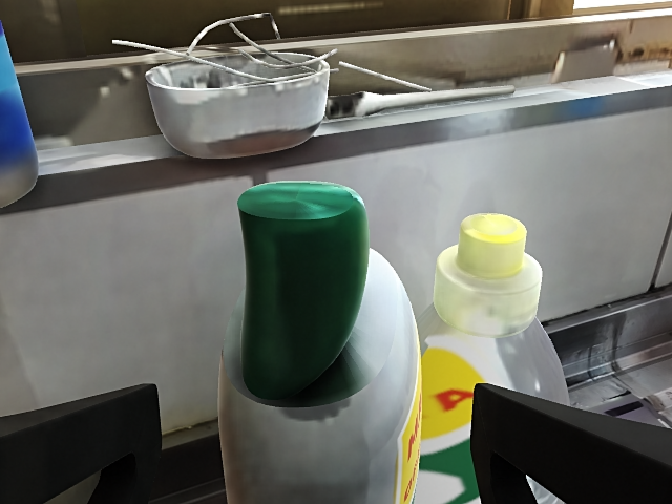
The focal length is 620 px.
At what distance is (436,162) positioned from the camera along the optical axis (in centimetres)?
38.0

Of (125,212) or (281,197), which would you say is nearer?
(281,197)

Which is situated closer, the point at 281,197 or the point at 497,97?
the point at 281,197

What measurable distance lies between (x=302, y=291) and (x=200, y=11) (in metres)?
0.297

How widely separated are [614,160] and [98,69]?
345mm

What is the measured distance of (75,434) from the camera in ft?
0.268

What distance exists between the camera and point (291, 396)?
0.112 metres

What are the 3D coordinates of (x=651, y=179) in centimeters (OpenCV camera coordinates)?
(23.7, -5.5, 46.3)

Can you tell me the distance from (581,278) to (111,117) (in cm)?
36.2

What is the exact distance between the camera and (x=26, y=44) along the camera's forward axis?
12.93 inches

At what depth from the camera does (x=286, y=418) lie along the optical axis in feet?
0.359

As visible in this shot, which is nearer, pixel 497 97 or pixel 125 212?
pixel 125 212

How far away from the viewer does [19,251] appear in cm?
30.7

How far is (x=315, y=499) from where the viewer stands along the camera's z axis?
0.383ft

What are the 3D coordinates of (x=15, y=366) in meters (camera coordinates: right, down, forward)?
(-0.174, 0.063, 0.335)

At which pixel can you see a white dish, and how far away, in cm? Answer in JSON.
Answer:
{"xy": [244, 109], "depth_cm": 29.3}

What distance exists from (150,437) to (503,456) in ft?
0.203

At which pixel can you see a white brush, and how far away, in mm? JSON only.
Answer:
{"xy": [368, 106], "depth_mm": 367}

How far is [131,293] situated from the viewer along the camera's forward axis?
34.2 centimetres
